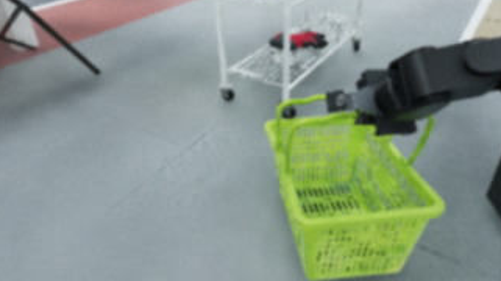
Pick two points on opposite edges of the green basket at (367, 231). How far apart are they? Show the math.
Actual size ~ 29.2 cm
Edges: (280, 192), (421, 176)
Size in pixels = sqrt((421 - 280)**2 + (192 - 176)**2) = 142 px
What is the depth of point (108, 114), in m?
1.293
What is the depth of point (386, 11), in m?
2.218
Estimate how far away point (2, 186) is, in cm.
98.8
